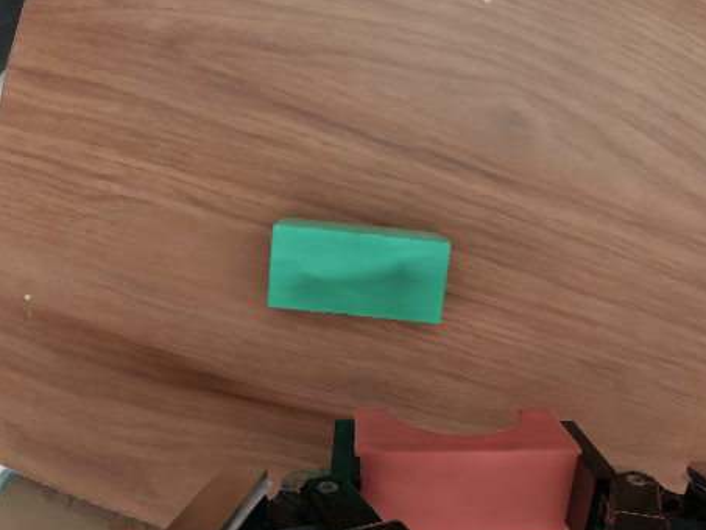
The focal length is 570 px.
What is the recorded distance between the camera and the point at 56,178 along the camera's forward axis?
214mm

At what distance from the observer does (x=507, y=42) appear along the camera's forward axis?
20.5 cm

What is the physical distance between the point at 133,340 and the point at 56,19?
0.467 feet

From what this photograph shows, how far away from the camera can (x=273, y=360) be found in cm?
22.7

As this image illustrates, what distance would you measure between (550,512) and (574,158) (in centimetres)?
13.7

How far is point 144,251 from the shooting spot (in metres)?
0.219

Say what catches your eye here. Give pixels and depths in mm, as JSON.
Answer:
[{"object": "red arch", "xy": [402, 469], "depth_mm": 135}, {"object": "green block", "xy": [390, 282], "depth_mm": 191}]

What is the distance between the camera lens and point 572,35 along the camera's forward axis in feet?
0.671

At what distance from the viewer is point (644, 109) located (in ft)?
0.685

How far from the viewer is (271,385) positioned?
8.99 inches

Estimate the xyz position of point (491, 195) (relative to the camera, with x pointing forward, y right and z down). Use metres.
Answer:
(0.215, 0.054, -0.027)

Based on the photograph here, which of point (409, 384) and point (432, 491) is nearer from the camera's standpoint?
point (432, 491)

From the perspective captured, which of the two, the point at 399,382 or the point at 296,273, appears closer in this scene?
the point at 296,273

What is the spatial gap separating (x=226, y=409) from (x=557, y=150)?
0.171m

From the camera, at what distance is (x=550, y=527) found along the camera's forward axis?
5.41 inches

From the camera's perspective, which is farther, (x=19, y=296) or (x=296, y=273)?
(x=19, y=296)

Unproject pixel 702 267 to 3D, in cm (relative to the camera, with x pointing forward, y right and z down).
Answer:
(21.9, 15.4, -0.2)

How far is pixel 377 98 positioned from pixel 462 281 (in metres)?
0.077
